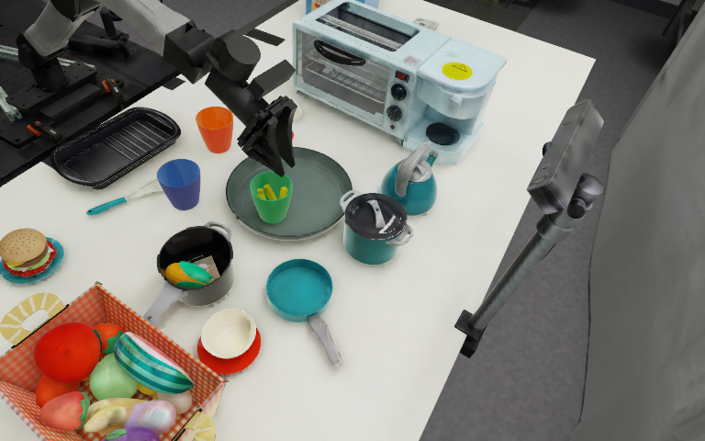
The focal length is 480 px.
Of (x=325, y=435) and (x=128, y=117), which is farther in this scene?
(x=128, y=117)

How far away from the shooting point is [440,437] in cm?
146.3

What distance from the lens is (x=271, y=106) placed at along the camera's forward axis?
811 mm

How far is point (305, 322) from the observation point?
2.653 ft

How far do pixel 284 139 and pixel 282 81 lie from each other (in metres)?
0.12

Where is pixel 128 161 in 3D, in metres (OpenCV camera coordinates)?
(-0.473, -0.125, 1.018)

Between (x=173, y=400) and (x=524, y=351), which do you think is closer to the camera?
(x=173, y=400)

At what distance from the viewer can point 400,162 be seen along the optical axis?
97.6cm

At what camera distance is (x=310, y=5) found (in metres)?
1.44

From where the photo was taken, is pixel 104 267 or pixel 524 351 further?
pixel 524 351

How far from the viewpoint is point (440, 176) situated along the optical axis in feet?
3.52

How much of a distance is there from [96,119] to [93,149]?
150mm

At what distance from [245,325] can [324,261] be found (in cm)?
19.3

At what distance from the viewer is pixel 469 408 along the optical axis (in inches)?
60.25

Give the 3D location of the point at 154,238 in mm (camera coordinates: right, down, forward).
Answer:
(-367, 33, 895)

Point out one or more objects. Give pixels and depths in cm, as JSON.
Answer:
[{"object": "black tray", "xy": [102, 166], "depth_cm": 100.0}, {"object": "red toy fruit", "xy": [74, 342], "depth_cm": 64.1}, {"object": "green cup", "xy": [277, 208], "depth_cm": 88.7}, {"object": "black pot", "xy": [188, 243], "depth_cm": 82.9}, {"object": "light blue toaster oven", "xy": [454, 74], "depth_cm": 96.6}, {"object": "toy strawberry", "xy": [75, 407], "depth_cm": 61.4}]

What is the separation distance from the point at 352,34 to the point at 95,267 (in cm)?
79.3

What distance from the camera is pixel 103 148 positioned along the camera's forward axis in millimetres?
1036
